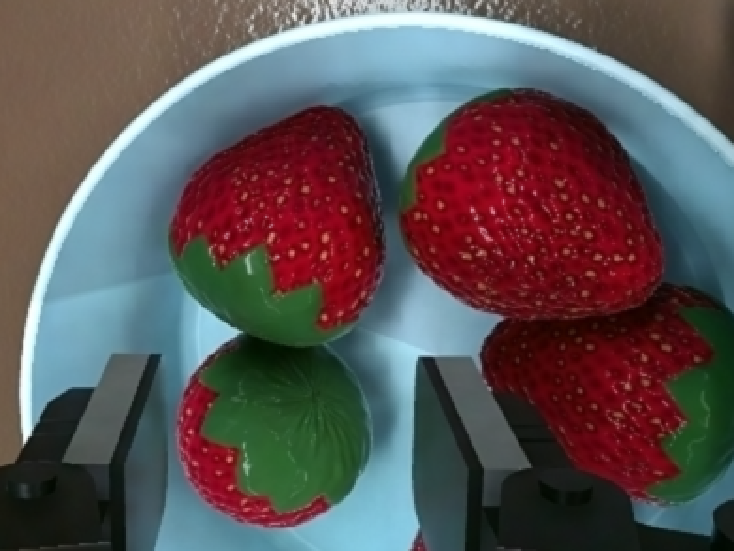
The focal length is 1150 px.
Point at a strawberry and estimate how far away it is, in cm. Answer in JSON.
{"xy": [260, 418], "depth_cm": 18.0}
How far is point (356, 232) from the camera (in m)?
0.18
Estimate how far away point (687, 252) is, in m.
0.19
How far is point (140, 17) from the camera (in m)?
0.21
